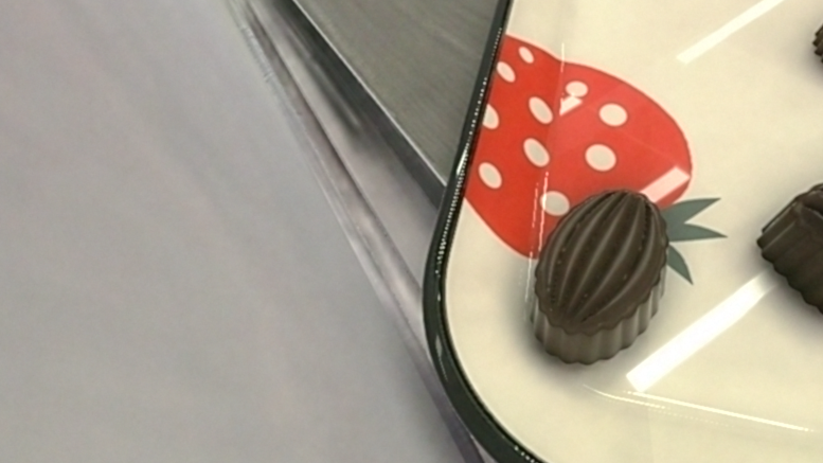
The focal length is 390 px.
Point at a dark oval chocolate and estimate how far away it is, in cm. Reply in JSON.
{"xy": [611, 282], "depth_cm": 7.0}
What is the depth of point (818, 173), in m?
0.089
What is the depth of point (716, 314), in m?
0.081
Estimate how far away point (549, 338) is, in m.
0.079
